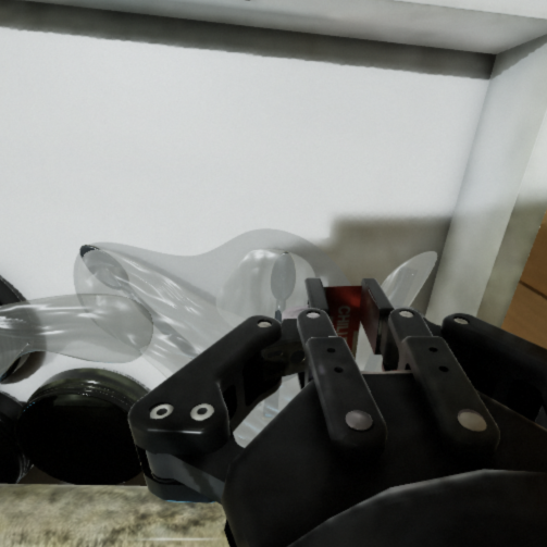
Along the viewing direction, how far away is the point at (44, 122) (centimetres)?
19.9cm
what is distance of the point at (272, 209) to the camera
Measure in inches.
8.3in
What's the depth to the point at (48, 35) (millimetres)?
186mm
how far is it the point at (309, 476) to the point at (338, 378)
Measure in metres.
0.025m
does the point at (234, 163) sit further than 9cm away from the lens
yes
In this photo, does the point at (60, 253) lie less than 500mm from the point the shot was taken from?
yes
